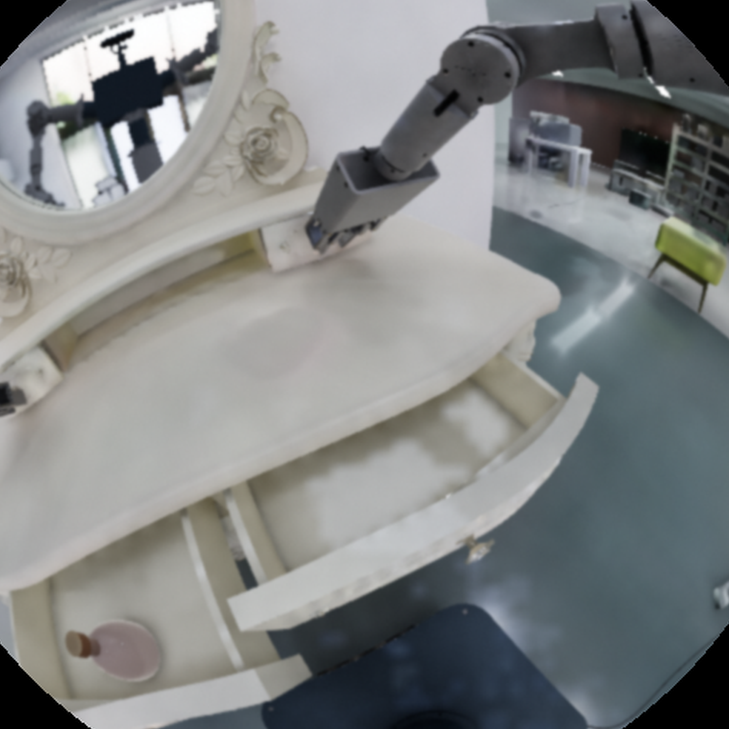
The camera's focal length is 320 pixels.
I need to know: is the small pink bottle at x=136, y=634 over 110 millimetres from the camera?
Yes

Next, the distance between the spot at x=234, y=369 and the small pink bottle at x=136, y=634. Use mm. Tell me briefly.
Just about 335 millimetres.

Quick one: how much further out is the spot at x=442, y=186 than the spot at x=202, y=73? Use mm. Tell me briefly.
Roughly 409 millimetres.

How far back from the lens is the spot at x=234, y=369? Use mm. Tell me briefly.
The depth is 309 millimetres.

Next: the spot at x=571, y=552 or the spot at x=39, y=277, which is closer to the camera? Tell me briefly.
The spot at x=39, y=277, by the look of it.

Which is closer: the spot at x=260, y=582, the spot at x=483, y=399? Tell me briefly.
The spot at x=260, y=582 is closest.

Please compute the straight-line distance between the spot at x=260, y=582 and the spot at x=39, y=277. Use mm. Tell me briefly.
Around 570 millimetres, point to point.

